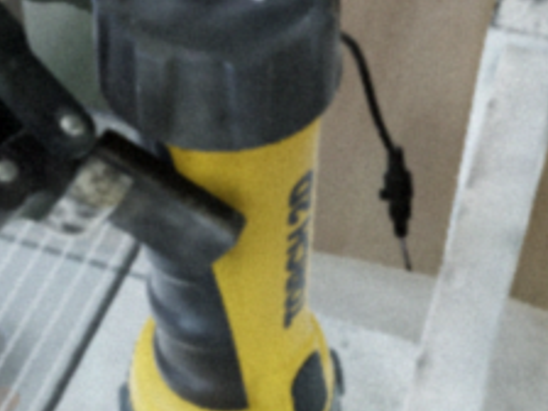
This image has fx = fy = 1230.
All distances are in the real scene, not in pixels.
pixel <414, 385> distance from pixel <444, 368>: 0.009 meters
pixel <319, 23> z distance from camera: 0.244 meters
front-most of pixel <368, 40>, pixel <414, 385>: Pixel <414, 385>
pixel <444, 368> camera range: 0.316 meters
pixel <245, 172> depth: 0.266 meters
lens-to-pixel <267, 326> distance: 0.318 meters
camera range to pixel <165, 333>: 0.328 meters
